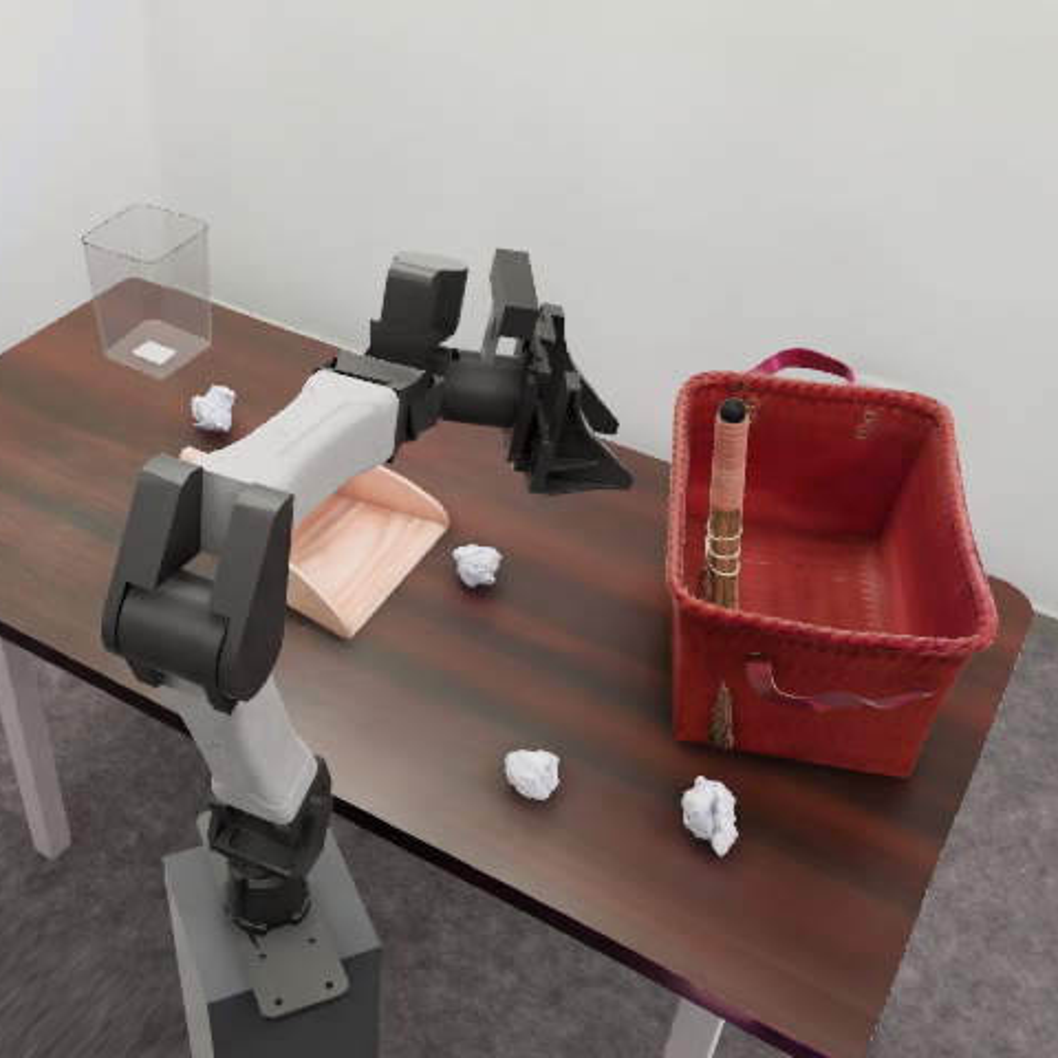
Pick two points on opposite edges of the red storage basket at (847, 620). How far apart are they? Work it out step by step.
Physical size ≈ 26.2 cm
Opposite edges: (668, 555), (982, 568)
Size in the image = sqrt((982 - 668)^2 + (568 - 555)^2) = 314 px
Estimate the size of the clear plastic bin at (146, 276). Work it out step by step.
Physical size ≈ 22.1 cm
Opposite edges: (142, 203), (154, 379)
Size in the image = sqrt((154 - 142)^2 + (379 - 203)^2) = 176 px
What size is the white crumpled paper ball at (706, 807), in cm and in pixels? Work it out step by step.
Physical size ≈ 4.9 cm
Opposite edges: (686, 791), (736, 831)
Size in the image = sqrt((736 - 686)^2 + (831 - 791)^2) = 64 px
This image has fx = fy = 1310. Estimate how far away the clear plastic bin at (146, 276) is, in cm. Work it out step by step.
Distance = focal length * physical size / size in the image = 1310 * 22.1 / 176 = 164.5 cm
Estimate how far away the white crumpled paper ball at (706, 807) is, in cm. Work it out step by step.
Distance = focal length * physical size / size in the image = 1310 * 4.9 / 64 = 100.3 cm
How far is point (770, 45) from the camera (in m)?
2.04
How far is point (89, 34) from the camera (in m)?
2.62
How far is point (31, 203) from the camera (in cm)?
266.5
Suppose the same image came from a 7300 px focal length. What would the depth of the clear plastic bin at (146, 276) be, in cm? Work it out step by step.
Distance = focal length * physical size / size in the image = 7300 * 22.1 / 176 = 916.6 cm
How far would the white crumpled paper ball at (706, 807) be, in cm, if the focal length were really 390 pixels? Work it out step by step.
Distance = focal length * physical size / size in the image = 390 * 4.9 / 64 = 29.9 cm
